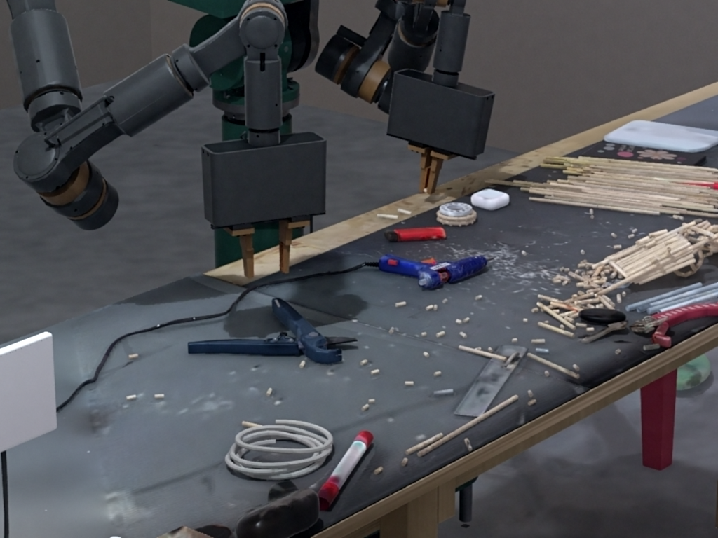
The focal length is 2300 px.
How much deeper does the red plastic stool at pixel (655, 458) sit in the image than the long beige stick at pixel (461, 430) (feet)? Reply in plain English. Along the optical axis, the red plastic stool at pixel (655, 458) is offset behind the long beige stick at pixel (461, 430) by 5.3 feet.
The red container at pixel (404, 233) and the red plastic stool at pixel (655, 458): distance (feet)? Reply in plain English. The Euclidean distance from the red container at pixel (404, 233) to the red plastic stool at pixel (655, 458) measures 3.8 feet.
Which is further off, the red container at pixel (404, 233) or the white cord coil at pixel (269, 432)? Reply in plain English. Looking at the red container at pixel (404, 233) and the white cord coil at pixel (269, 432), the one further back is the red container.
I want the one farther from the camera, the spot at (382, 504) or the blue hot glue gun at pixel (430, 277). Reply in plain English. Comparing how far the spot at (382, 504) and the blue hot glue gun at pixel (430, 277) are from the camera, the farther is the blue hot glue gun at pixel (430, 277).
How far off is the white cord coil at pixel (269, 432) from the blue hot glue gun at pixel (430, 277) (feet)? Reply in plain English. The estimated distance from the white cord coil at pixel (269, 432) to the blue hot glue gun at pixel (430, 277) is 1.7 feet.
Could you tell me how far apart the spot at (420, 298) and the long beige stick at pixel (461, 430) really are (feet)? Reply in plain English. A string stretched from the spot at (420, 298) to the long beige stick at pixel (461, 430) would measure 1.4 feet.
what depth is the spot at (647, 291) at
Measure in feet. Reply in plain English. From the viewpoint of this photo, the spot at (647, 291) is 9.5 feet away.
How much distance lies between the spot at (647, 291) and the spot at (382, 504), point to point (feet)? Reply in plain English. The spot at (647, 291) and the spot at (382, 504) sit about 2.3 feet from each other.
